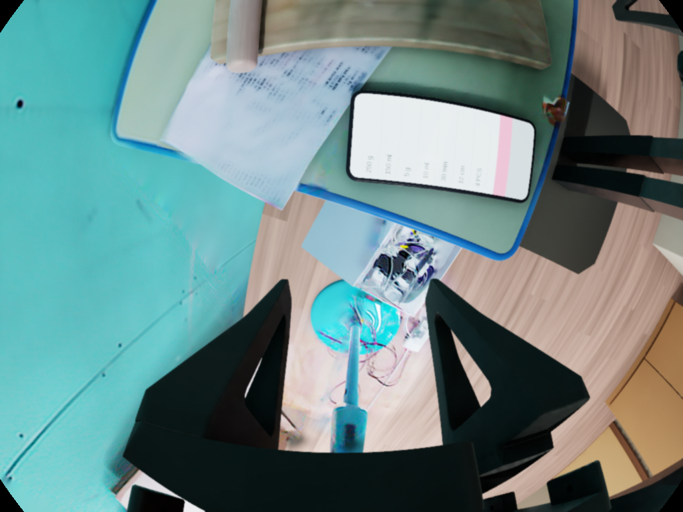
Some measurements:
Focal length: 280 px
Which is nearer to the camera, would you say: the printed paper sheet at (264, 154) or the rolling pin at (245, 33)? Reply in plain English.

Depth-wise, of the printed paper sheet at (264, 154) and the rolling pin at (245, 33), the nearer is the rolling pin.

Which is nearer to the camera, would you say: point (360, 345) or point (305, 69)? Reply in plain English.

Depth-wise, of point (360, 345) and point (305, 69), the nearer is point (305, 69).

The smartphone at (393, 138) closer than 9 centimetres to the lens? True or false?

false

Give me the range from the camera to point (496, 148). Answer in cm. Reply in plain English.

The estimated depth of point (496, 148) from the camera is 19.6 centimetres.

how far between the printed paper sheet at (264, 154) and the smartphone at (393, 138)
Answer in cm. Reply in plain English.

The printed paper sheet at (264, 154) and the smartphone at (393, 138) sit about 10.9 centimetres from each other.

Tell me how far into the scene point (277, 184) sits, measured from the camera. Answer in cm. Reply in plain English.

From the lens, point (277, 184) is about 23.1 centimetres away.

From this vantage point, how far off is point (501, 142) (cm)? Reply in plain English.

The depth of point (501, 142) is 19.4 centimetres.

